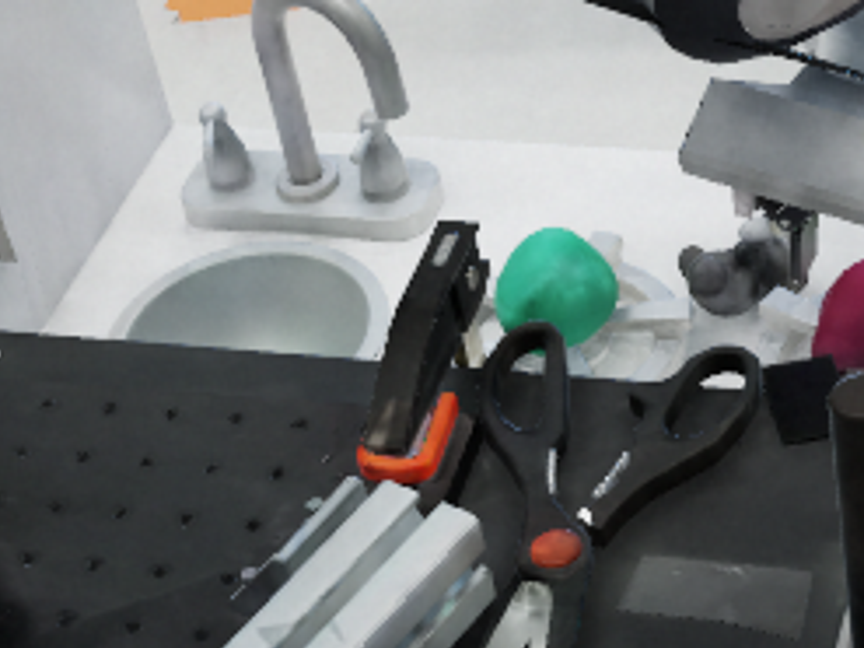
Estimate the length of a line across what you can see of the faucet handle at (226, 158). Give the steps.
Physical size ≈ 5.4 cm
Endpoints: (215, 101), (233, 191)
Size in pixels = √((233 - 215)² + (191 - 101)²) = 92 px
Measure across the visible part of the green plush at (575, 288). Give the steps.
Physical size ≈ 6.2 cm
Endpoints: (500, 271), (618, 298)
Size in pixels = √((618 - 500)² + (298 - 271)²) = 121 px
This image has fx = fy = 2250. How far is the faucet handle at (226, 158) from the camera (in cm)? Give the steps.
Depth = focal length · physical size / size in pixels = 2250 · 5.4 / 92 = 132.1 cm
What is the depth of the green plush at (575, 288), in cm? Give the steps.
Depth = focal length · physical size / size in pixels = 2250 · 6.2 / 121 = 115.3 cm
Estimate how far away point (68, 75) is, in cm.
129.7
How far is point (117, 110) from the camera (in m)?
1.355
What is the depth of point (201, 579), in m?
0.759
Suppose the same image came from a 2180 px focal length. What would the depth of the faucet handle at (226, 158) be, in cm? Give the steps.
Depth = focal length · physical size / size in pixels = 2180 · 5.4 / 92 = 128.0 cm
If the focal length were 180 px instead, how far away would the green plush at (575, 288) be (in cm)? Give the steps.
Depth = focal length · physical size / size in pixels = 180 · 6.2 / 121 = 9.2 cm
